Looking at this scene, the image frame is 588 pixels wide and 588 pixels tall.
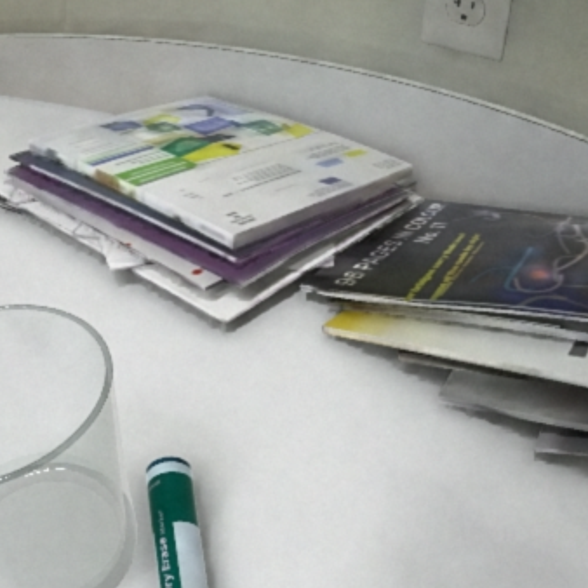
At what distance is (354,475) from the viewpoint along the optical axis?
0.802ft

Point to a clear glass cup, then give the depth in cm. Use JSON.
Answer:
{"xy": [26, 491], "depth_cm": 12.8}

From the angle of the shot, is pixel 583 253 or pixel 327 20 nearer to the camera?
pixel 583 253

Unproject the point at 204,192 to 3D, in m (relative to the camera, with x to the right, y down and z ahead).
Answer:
(-0.059, -0.069, 0.375)

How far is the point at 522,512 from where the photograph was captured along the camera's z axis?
0.767 ft

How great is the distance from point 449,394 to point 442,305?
0.159 feet

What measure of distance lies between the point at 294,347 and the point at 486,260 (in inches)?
5.53

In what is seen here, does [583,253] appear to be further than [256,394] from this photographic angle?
Yes

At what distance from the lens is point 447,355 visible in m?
0.277

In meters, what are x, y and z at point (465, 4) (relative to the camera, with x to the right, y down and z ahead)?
(0.149, -0.251, 0.434)

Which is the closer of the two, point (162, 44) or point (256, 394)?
point (256, 394)

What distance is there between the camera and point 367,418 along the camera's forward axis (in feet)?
0.905

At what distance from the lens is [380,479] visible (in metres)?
0.244

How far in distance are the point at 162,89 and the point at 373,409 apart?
50.1 centimetres

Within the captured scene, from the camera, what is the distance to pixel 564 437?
10.09 inches

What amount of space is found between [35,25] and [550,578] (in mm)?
901

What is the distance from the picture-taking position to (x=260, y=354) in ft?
1.017

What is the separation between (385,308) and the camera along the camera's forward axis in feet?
1.058
